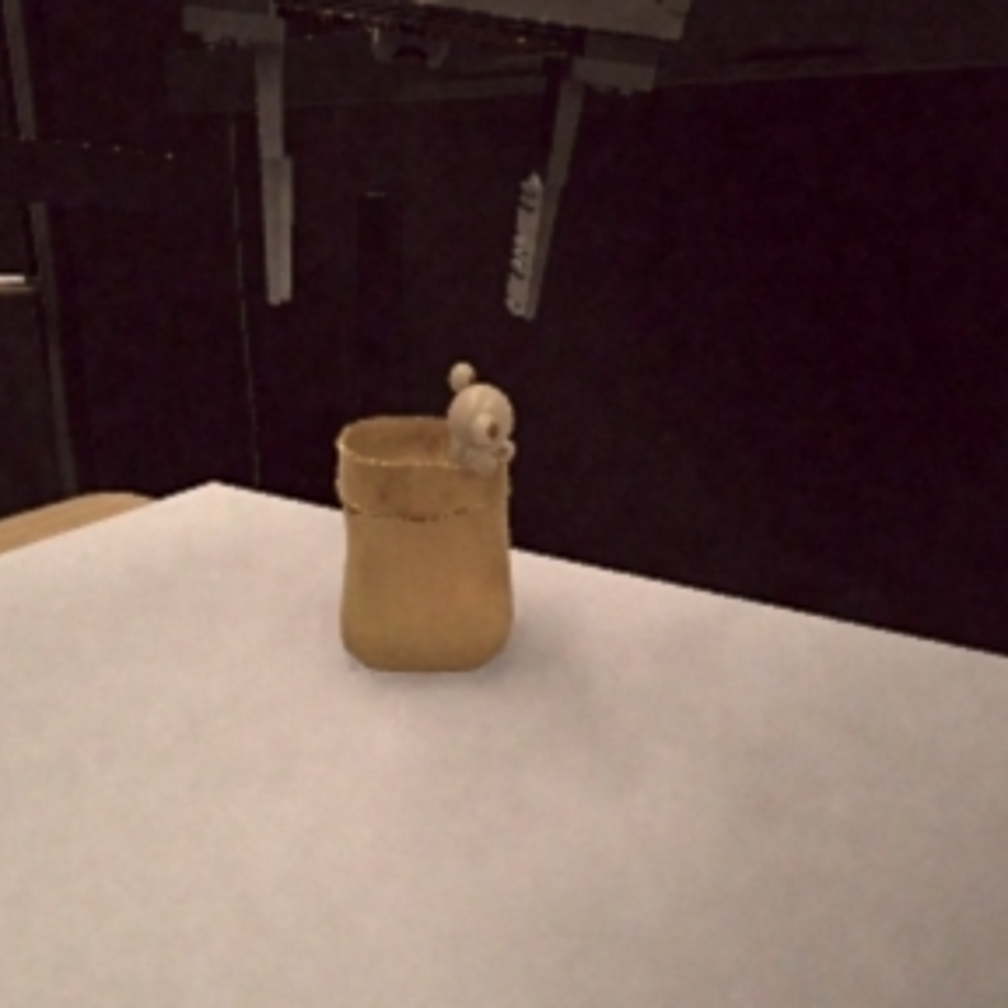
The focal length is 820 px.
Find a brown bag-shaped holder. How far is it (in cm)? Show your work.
Location: (432, 621)
Endpoints: (343, 518), (506, 518)
Span in the image = 506 − 343 = 163 px
Real span ≈ 5.7 cm
Distance from the camera = focal length × real span / span in the image = 820 × 5.7 / 163 = 28.7 cm
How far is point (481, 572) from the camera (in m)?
0.281
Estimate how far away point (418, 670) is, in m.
0.287
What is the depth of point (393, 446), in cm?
33.7
